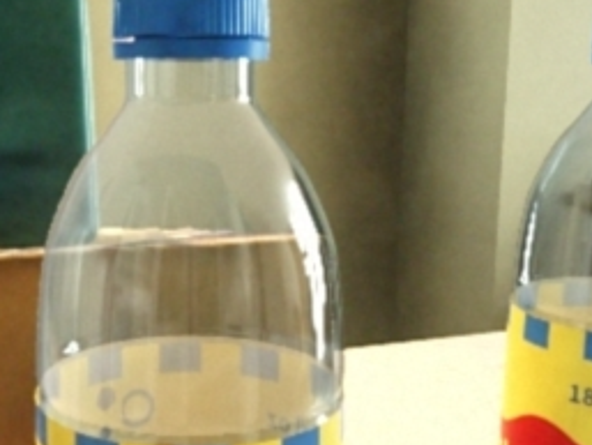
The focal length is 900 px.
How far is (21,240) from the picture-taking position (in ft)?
1.010

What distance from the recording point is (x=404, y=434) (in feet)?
1.631

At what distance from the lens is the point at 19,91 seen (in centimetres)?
30.7

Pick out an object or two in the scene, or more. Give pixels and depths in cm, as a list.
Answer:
- water bottle (233, 347): 15.7 cm

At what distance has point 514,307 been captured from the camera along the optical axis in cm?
26.6

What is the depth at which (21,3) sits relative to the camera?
30.7cm

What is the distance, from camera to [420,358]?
634 mm

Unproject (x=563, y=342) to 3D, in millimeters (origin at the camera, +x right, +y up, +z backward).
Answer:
(70, -32, -248)

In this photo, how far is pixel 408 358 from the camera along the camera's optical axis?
2.077ft

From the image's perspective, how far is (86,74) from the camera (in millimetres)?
314
